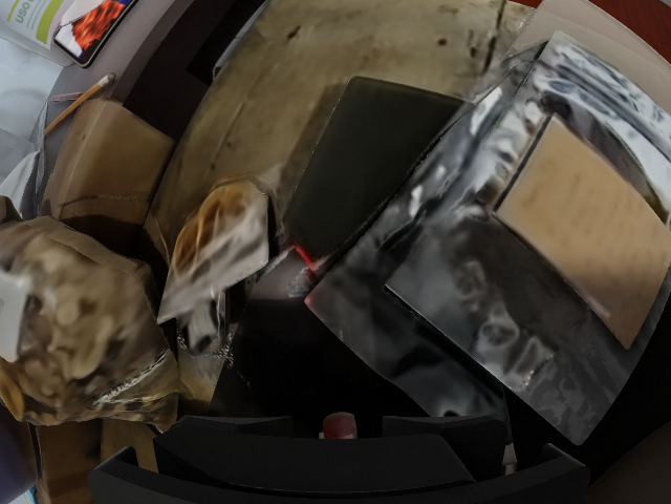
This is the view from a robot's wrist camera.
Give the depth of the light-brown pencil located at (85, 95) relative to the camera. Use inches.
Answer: The depth is 6.6in.
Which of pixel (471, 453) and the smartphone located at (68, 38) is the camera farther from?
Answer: That would be the smartphone located at (68, 38).
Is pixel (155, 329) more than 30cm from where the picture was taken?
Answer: nope
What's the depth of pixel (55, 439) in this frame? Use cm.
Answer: It's roughly 18.1cm from the lens.
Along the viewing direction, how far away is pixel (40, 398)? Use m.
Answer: It's about 0.099m away.
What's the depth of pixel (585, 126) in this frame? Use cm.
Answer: Maybe 12.3cm.
